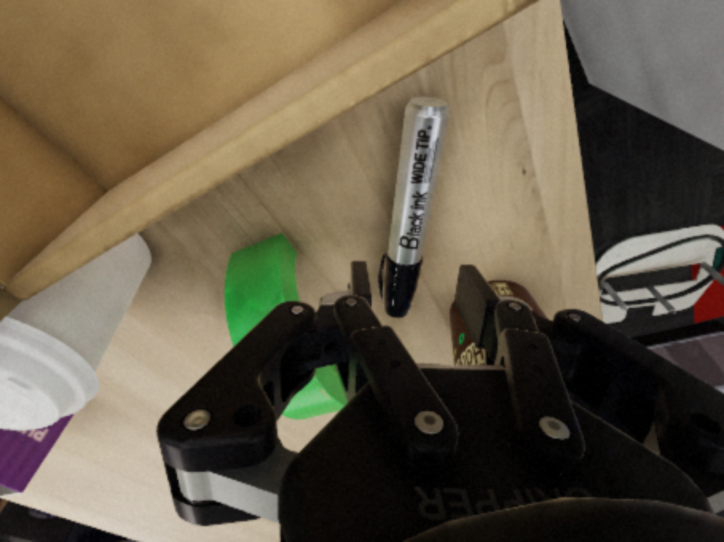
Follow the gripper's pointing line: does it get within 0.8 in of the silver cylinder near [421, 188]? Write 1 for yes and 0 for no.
0
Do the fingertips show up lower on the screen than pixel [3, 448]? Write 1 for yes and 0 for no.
0.
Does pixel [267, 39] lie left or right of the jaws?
Going by the photo, left.
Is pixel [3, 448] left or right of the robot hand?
Left, no doubt.
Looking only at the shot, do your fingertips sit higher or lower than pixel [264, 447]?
The fingertips are higher in the shot.
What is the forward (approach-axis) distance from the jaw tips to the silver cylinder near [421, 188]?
That'd be 2.4 cm.
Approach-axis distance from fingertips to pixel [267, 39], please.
2.5 cm along the approach axis.
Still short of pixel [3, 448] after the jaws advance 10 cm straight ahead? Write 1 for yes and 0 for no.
0
